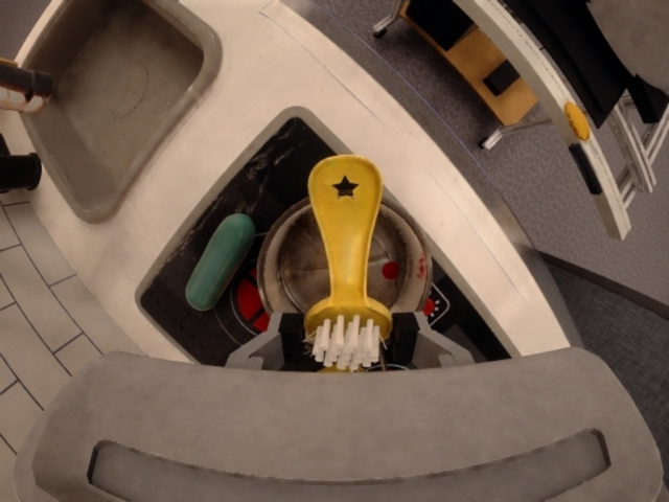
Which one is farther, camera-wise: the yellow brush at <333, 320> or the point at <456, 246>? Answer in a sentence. The point at <456, 246> is further away.
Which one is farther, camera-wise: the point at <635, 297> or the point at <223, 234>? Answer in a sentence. The point at <635, 297> is further away.
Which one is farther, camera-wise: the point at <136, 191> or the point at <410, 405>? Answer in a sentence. The point at <136, 191> is further away.
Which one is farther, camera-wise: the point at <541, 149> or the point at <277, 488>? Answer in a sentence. The point at <541, 149> is further away.
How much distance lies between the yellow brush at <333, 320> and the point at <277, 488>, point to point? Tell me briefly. Around 8.4 centimeters.
